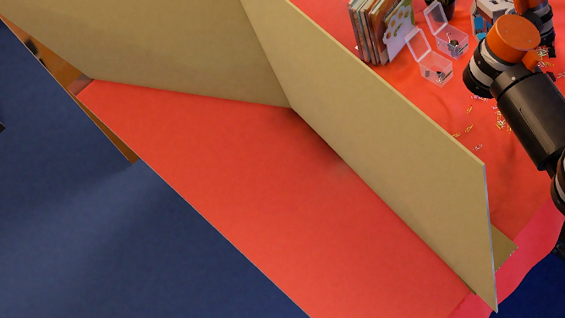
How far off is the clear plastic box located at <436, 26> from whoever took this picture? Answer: 1.84 metres.
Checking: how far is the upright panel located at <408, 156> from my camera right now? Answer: 1.24 metres.
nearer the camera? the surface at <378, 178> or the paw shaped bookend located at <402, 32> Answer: The surface at <378, 178>.
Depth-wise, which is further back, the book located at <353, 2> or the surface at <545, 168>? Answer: The book located at <353, 2>.
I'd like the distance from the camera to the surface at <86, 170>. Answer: 3.04 metres.
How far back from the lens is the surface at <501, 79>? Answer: 1.23 metres.
